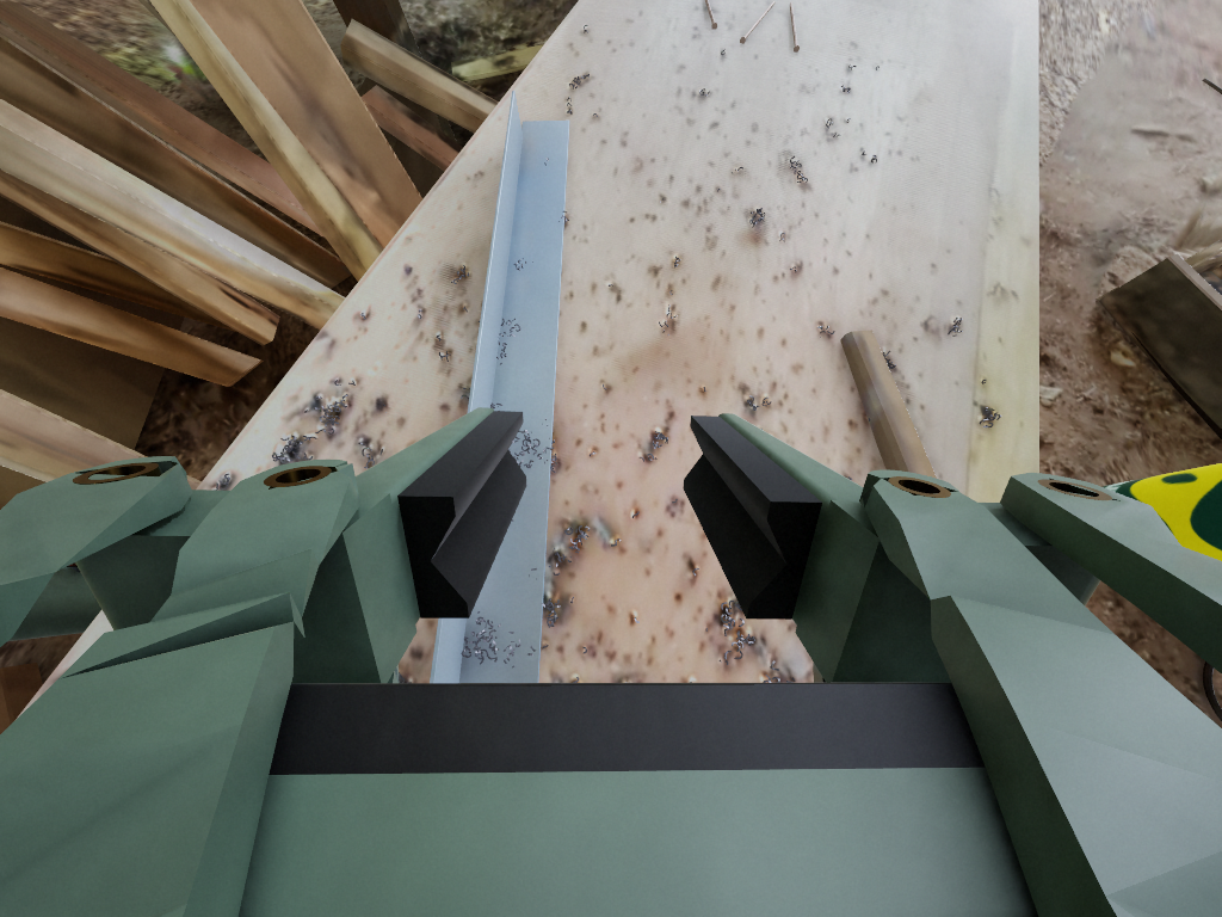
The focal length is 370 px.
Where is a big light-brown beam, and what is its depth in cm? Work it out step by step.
Location: (326, 94)
Endpoints: (286, 125), (348, 76)
Apparent size = sqrt((348 - 286)^2 + (125 - 76)^2) = 79 px
Physical size: about 7.1 cm
Depth = focal length * physical size / apparent size = 370 * 7.1 / 79 = 33.3 cm
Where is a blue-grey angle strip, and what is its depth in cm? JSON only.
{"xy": [506, 590], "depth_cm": 14.9}
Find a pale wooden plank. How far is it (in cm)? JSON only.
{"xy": [247, 272], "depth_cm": 51.4}
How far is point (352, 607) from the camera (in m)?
0.043
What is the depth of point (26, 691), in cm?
45.9
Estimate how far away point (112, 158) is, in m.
0.468
